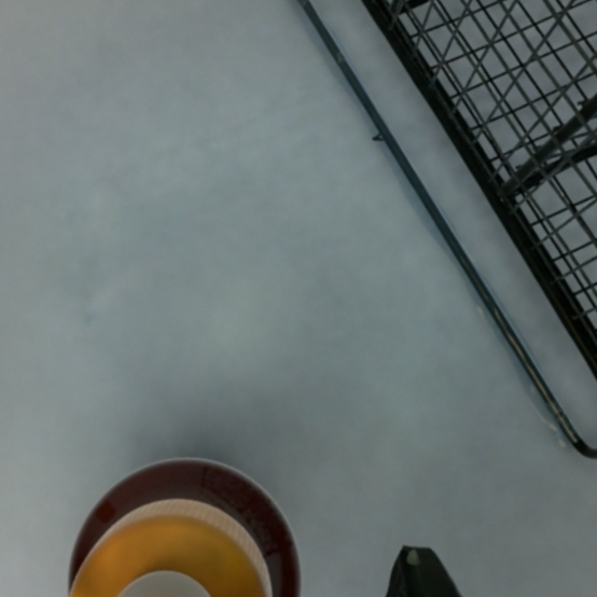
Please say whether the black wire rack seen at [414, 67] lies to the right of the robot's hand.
yes
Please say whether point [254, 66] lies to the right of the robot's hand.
yes
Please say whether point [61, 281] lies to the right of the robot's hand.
no
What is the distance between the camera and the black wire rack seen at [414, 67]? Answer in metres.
approximately 0.230 m
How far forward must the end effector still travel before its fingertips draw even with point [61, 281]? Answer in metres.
approximately 0.156 m
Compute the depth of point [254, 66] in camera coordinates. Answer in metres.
approximately 0.283 m
